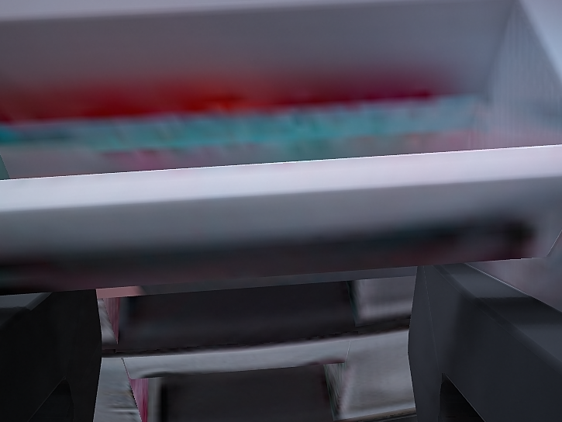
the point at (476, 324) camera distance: 2.5 inches
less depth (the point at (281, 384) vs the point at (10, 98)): the point at (10, 98)
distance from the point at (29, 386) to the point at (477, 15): 1.9 inches
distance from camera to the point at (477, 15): 2.6 inches
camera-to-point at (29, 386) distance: 2.4 inches
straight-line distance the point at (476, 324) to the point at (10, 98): 1.8 inches
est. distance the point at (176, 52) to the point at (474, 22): 1.0 inches
